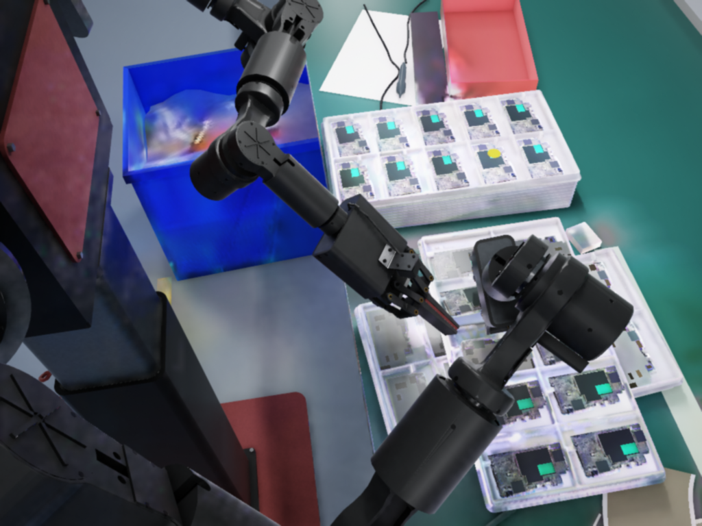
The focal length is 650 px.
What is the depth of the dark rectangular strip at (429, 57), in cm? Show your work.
Actual size: about 6.4 cm
Edges: (412, 59), (443, 57)
Size in pixels = sqrt((443 - 412)^2 + (59 - 57)^2) = 31 px
Depth = focal length * actual size / size in pixels = 650 * 6.4 / 31 = 134.2 cm
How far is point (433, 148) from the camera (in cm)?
111.8
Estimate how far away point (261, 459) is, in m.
1.61
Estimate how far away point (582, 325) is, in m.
0.52
